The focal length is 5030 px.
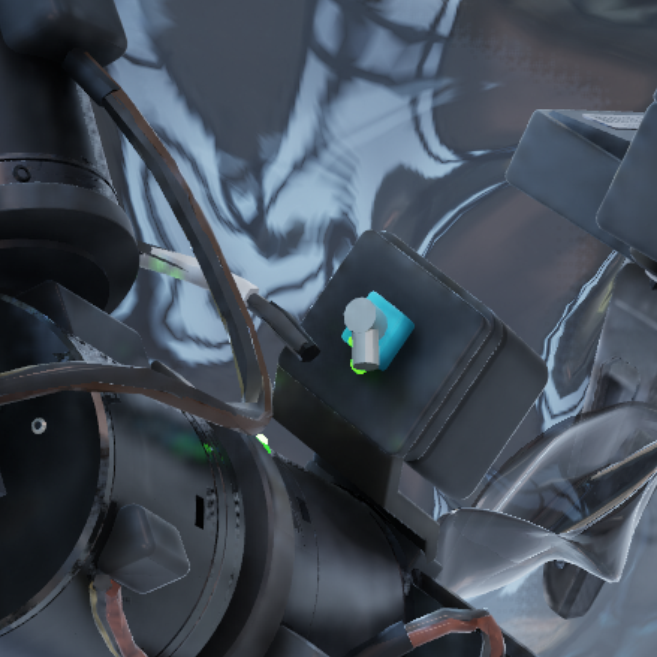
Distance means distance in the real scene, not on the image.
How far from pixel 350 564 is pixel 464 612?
0.079 ft

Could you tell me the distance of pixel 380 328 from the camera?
0.83m

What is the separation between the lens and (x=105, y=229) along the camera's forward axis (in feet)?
2.61

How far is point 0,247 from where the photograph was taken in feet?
2.57

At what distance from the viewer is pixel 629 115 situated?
38.67 inches

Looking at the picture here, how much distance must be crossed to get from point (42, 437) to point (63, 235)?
4.7 centimetres

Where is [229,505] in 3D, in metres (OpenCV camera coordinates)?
(-0.016, 0.028, 0.793)

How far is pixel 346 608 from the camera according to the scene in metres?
0.83

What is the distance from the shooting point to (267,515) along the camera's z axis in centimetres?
80.3

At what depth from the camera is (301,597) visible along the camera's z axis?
81.4 cm

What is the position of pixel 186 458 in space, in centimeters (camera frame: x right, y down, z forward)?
(-2.2, 2.0, 78.2)

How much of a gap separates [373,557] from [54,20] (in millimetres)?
110

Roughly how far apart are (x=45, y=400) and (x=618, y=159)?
226 mm

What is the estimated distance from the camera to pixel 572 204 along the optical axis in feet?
3.15

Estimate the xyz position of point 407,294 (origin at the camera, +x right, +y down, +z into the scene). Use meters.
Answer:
(0.013, -0.006, 0.835)

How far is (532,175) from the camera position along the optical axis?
966mm
